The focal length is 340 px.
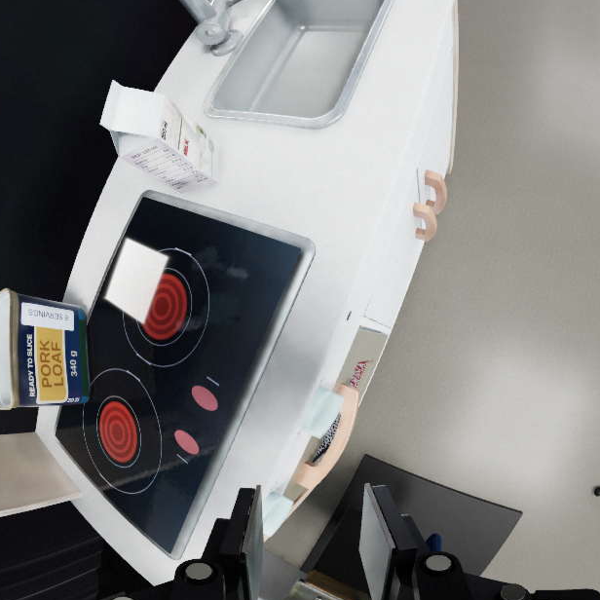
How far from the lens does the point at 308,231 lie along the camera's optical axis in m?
0.218

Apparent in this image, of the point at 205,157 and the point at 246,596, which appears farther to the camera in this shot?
the point at 205,157

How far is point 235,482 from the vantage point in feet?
0.697

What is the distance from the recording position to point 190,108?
0.278 meters

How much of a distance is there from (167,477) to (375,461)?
1.664ft

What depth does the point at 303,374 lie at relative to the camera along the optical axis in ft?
0.679

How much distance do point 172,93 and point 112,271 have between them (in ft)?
0.629

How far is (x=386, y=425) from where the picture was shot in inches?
25.30

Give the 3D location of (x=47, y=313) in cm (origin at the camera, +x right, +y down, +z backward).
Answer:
(-21.3, 1.4, -23.6)

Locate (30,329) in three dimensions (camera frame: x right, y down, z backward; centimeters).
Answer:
(-21.6, 2.8, -21.8)

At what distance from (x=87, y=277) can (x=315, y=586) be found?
0.408 m

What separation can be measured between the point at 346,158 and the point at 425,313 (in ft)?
1.628

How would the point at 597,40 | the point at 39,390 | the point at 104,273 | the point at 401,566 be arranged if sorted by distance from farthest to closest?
the point at 597,40
the point at 104,273
the point at 39,390
the point at 401,566

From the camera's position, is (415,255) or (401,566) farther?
(415,255)

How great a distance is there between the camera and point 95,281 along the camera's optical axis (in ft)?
0.946

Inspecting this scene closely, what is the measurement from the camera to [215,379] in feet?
0.730

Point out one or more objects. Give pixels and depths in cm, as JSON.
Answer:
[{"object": "milk carton", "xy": [137, 125], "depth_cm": 17.6}, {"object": "grey sink basin", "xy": [318, 22], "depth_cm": 29.8}, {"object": "canned meat", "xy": [27, 364], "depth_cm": 20.9}]

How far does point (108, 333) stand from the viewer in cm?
26.6
